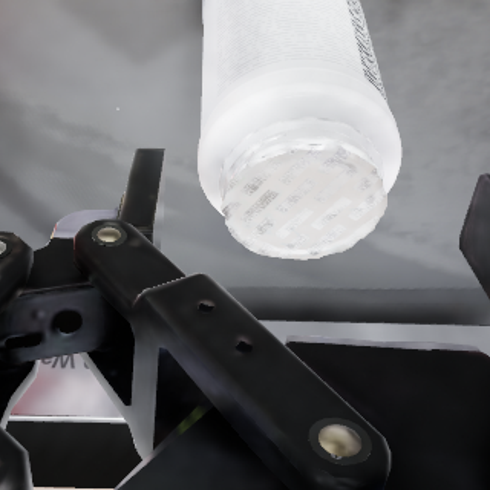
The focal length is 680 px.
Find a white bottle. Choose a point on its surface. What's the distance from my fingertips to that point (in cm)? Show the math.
Where the fingertips would meet: pixel (312, 179), depth ~ 17.1 cm
White bottle: pixel (267, 118), depth ~ 16.1 cm
Ahead = object depth - fingertip depth = 16.1 - 17.1 = -1.0 cm
Right of the fingertips ~ -1.2 cm
Down from the fingertips ~ -1.4 cm
Distance = sqrt(ahead**2 + right**2 + down**2) = sqrt((-1.0)**2 + (-1.2)**2 + (-1.4)**2) = 2.1 cm
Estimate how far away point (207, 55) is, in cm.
19.6
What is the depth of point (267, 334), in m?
0.09
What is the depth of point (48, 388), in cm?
31.5
